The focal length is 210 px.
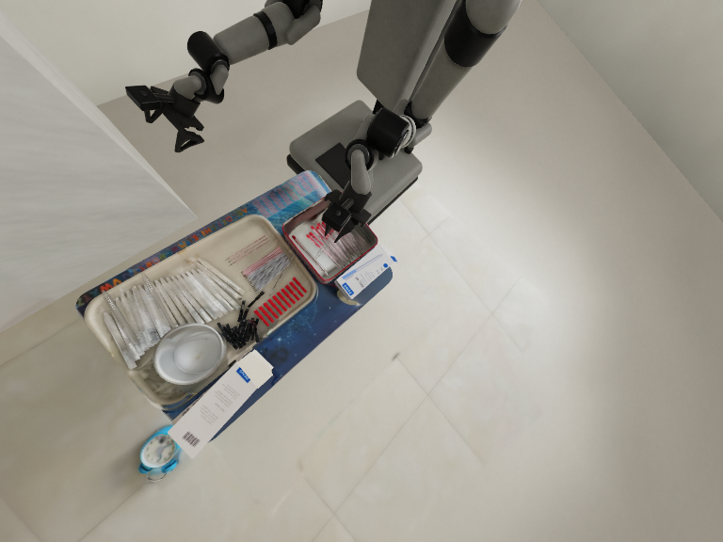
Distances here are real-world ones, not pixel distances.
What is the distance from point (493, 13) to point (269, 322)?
0.68 m

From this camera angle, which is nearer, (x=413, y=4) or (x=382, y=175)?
(x=413, y=4)

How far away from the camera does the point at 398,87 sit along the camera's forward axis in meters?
0.59

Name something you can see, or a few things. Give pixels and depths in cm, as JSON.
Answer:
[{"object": "tin box", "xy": [299, 222], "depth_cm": 55.4}, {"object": "blue alarm clock", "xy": [160, 455], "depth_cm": 71.8}, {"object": "beige tray", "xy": [204, 250], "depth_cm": 49.5}, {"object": "white pen boxes", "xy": [243, 373], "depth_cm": 41.0}, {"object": "silver round pot", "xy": [188, 352], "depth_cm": 44.9}, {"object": "white pen box", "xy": [380, 260], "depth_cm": 52.8}]

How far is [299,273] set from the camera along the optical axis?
537 millimetres

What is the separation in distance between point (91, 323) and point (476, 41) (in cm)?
86.5

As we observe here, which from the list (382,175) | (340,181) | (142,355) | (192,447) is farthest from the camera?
(382,175)

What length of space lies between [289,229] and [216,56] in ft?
1.34

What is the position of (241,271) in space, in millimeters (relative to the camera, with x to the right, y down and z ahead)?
(-283, 1, 506)

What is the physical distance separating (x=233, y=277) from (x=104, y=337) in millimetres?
242

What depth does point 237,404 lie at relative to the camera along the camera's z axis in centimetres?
39.8

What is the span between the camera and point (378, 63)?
22.99 inches

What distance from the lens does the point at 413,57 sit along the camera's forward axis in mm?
525

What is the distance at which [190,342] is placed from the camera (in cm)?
45.3

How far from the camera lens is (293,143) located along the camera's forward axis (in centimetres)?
90.4

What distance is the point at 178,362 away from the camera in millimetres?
441

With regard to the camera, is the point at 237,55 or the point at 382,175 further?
the point at 382,175

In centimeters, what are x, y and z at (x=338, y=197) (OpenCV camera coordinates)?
(-5.1, -16.4, 47.6)
